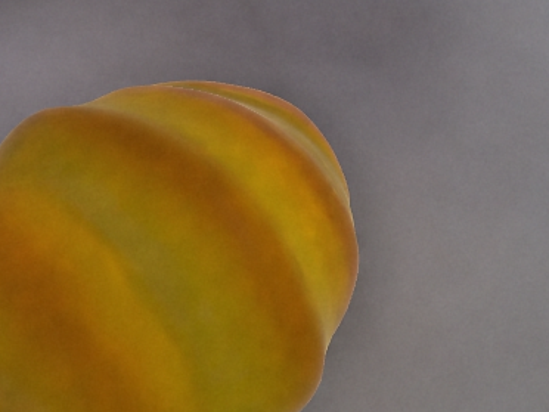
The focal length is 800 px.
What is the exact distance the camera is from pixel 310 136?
0.15m

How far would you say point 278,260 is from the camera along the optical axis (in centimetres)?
12.0

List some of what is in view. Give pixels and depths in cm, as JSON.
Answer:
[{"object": "striped bread roll", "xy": [121, 270], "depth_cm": 11.2}]

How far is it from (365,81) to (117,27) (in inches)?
2.35

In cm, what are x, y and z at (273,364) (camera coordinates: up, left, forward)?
(-2.4, 0.0, 12.2)

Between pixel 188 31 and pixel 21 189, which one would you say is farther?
pixel 188 31

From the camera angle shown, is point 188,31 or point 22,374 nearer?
point 22,374

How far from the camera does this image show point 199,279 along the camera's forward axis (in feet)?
0.38

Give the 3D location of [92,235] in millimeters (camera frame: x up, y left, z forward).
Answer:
(-4, 26, 113)

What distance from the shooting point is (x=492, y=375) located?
17.0 cm

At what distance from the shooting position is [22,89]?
7.10 inches

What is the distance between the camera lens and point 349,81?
19.4 centimetres

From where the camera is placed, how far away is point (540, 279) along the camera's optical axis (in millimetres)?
181

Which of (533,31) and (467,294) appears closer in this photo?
(467,294)

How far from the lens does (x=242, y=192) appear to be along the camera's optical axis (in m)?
0.12

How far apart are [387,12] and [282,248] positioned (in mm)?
102

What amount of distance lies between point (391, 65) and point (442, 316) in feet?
0.20

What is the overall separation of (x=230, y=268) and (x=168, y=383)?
0.062 feet
